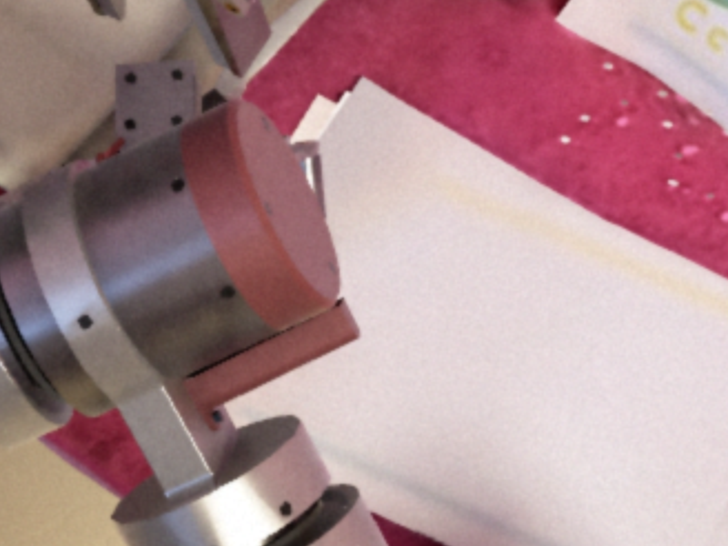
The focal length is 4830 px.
Operator: How much distance lies between the spot at pixel (618,471) and the spot at pixel (258,174), point to point? Answer in m. Digits only.
Robot: 0.51
Operator: Give an estimate of the distance between the spot at pixel (666,420) and the spot at pixel (231,471). Answer in m. Digits only.
Robot: 0.49
Operator: What's the depth to the spot at pixel (385,511)? Answer in m. Digits only.
Robot: 1.82
Operator: Using depth, how far is the spot at pixel (633,480) from the spot at pixel (385,511)? Answer in m. Digits only.
Robot: 0.09
Operator: Find which of the spot at pixel (231,471) and the spot at pixel (633,480) lies farther from the camera.
Robot: spot at pixel (633,480)
